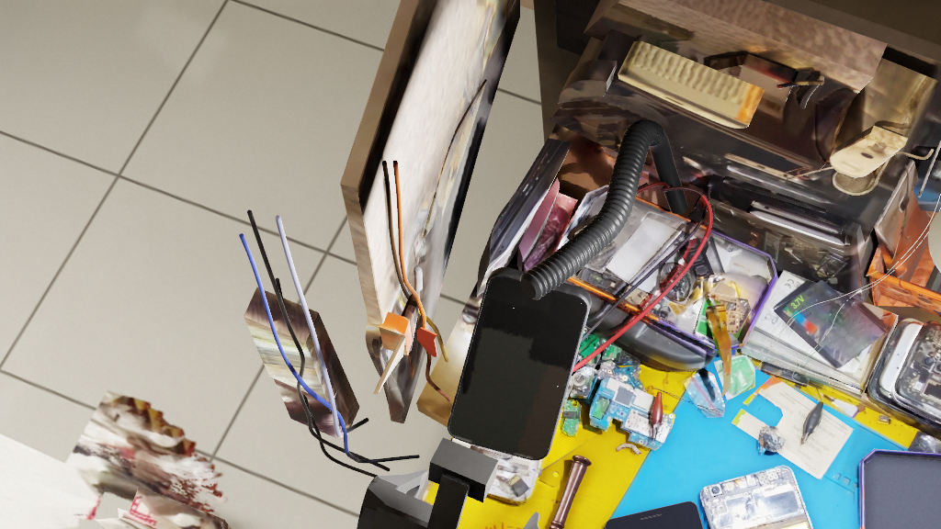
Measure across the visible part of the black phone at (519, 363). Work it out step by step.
True size ≈ 8.1 cm
Opposite edges: (467, 349), (570, 377)
Size in pixels = sqrt((570 - 467)^2 + (377 - 349)^2) = 107 px
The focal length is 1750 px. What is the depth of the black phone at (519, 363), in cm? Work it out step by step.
Distance from the camera = focal length * true size / size in pixels = 1750 * 8.1 / 107 = 132.5 cm
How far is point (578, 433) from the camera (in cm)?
145.3
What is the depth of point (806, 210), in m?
1.409
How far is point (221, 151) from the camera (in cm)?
236.4
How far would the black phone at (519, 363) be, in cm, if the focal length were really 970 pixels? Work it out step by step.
Distance from the camera = focal length * true size / size in pixels = 970 * 8.1 / 107 = 73.4 cm
